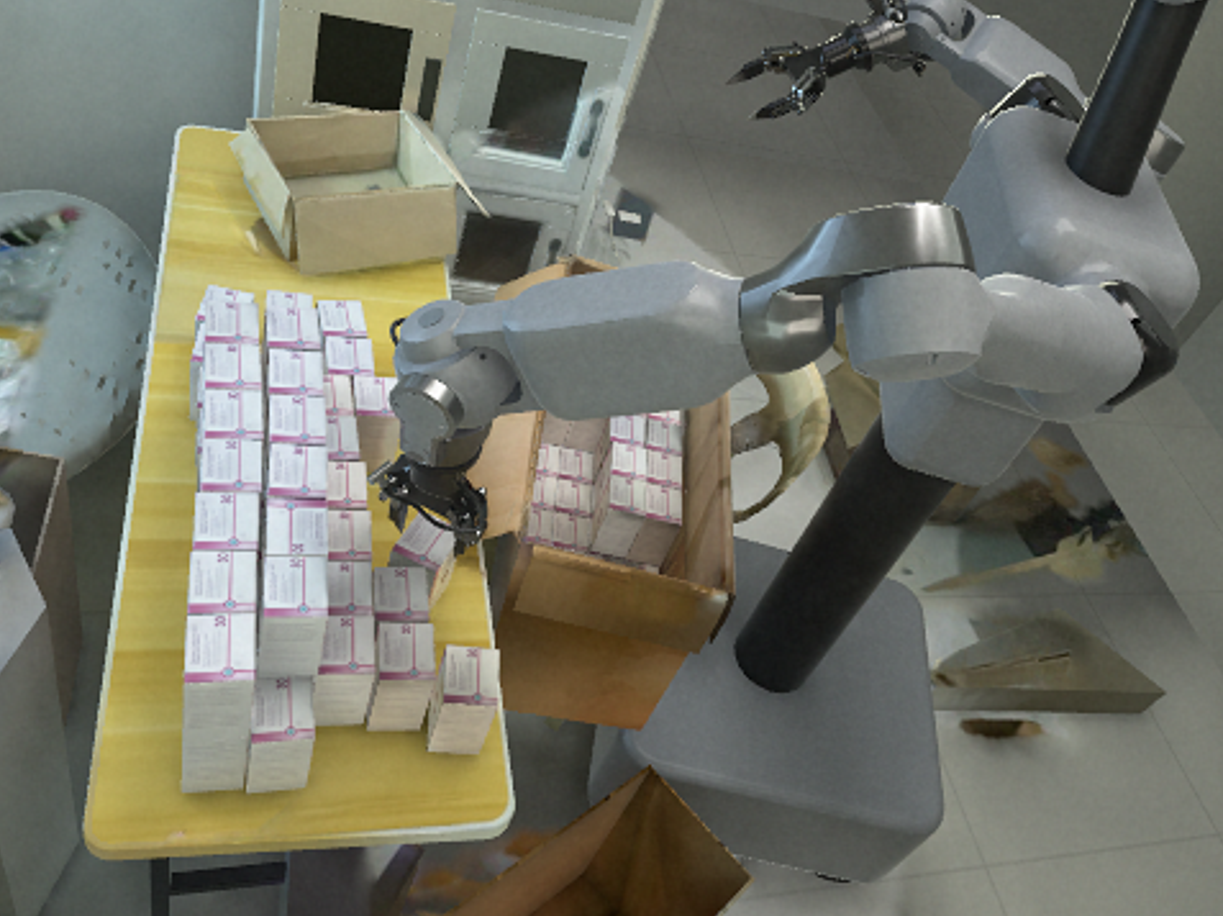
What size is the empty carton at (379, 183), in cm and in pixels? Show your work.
Actual size ≈ 27.5 cm
Endpoints: (254, 199), (458, 174)
Size in pixels = √((458 − 254)² + (199 − 174)²) = 206 px
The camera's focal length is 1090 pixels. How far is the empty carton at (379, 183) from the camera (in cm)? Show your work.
Depth = focal length × actual size / size in pixels = 1090 × 27.5 / 206 = 145.5 cm
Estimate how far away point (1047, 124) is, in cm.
116.0
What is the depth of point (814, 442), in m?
1.451
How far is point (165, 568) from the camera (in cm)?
109.2
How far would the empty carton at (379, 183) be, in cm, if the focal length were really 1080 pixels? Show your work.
Depth = focal length × actual size / size in pixels = 1080 × 27.5 / 206 = 144.2 cm
